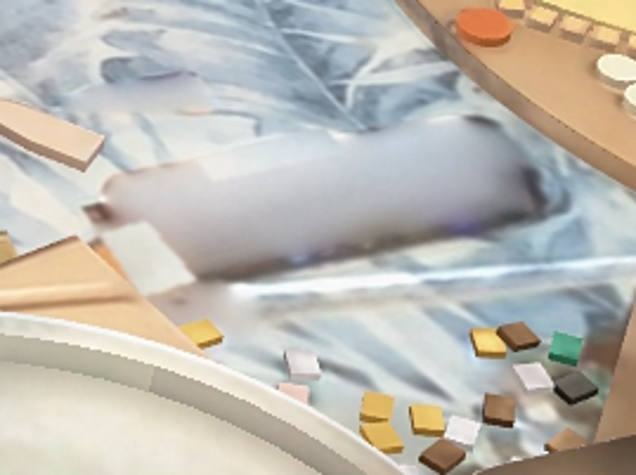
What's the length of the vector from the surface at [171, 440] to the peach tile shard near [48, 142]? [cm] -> 33.0
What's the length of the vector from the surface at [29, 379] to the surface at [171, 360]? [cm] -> 3.1
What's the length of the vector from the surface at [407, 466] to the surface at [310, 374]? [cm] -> 4.5
